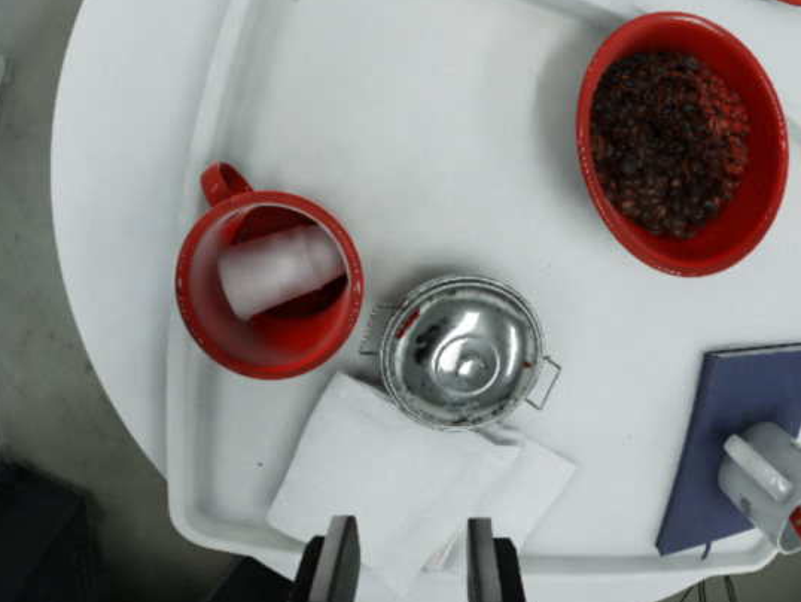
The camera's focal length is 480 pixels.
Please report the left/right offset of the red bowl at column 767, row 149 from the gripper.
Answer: 22.8 centimeters right
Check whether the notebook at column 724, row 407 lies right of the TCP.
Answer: yes
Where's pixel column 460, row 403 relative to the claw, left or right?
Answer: right
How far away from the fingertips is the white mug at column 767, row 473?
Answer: 29.7 centimeters
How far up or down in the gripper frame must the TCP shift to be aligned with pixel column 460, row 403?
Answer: 2.6 centimeters down
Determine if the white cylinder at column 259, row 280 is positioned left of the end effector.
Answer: yes
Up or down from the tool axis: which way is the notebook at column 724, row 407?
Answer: down
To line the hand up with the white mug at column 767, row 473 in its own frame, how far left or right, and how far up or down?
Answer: 25.3 centimeters right and 8.7 centimeters down
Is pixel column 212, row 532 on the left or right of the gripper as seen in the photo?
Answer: left
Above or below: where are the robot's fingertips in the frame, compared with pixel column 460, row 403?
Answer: below
